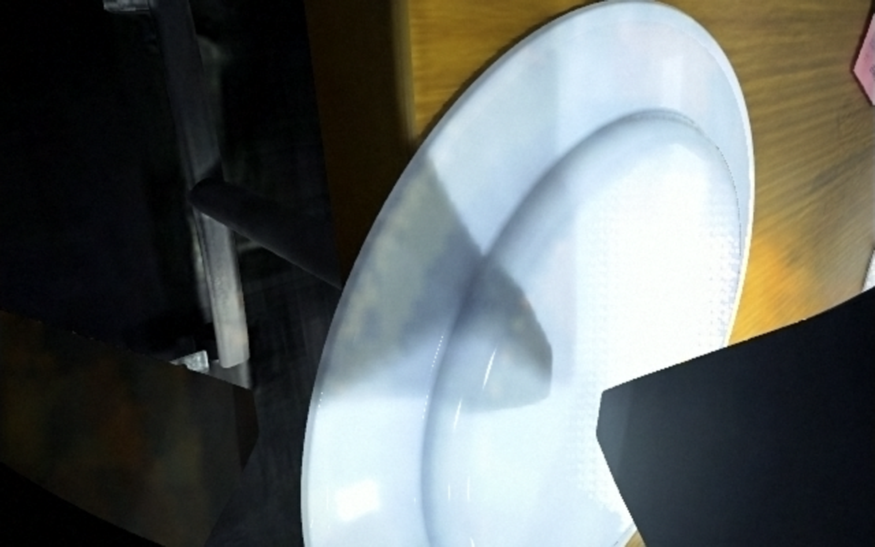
pixel <536, 47> offset from fingertips (metres) ... 0.021 to the right, 0.070 up, 0.017 forward
lateral gap from the jaws to pixel <833, 207> (metres) ... 0.208 to the right
gripper line to pixel <551, 305>, vertical (wrist cam) (metres) ... 0.020 up
pixel <833, 207> depth along approach from the gripper tips (metres) ... 0.176
pixel <551, 305> forward offset from the jaw tips along the gripper's axis (metres) ... 0.008
